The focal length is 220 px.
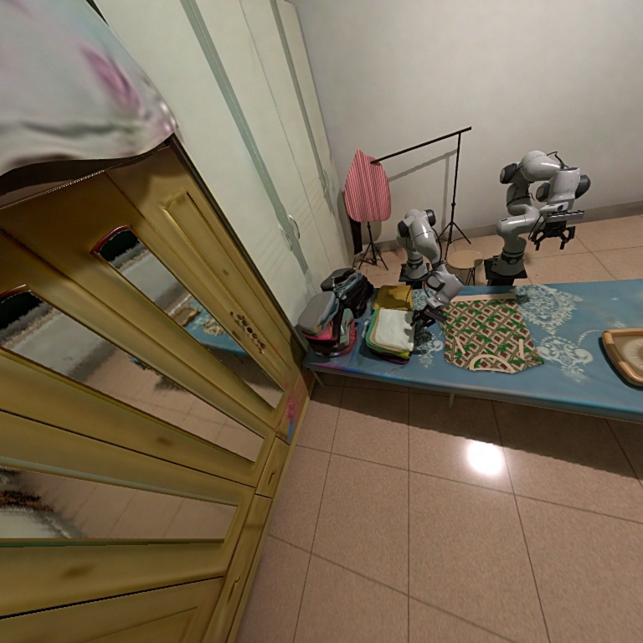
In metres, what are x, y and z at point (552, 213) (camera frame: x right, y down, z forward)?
(1.079, -0.507, 1.028)

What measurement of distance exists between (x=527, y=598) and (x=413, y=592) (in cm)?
46.2

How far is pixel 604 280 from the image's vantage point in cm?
176.7

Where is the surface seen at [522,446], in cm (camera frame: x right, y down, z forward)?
(114.5, 71.5, 125.4)

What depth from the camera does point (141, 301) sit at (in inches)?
29.22

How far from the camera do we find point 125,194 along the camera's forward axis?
689mm

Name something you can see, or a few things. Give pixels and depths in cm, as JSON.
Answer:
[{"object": "white wardrobe", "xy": [295, 134], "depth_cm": 161.6}, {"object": "white folded shirt", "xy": [396, 327], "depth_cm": 140.0}, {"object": "pink striped board", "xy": [364, 202], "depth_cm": 228.3}]

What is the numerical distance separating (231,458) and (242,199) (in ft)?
4.239

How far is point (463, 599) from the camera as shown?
977 millimetres

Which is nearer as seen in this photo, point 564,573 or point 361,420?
point 564,573

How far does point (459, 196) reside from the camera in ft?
7.802

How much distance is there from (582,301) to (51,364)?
2.300 metres

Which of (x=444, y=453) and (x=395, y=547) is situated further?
(x=444, y=453)

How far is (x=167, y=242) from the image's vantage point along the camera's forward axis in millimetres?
816

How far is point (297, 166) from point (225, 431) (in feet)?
5.904

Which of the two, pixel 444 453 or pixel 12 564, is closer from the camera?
pixel 12 564

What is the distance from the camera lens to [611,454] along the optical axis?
3.700ft

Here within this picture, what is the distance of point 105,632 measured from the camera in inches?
25.29
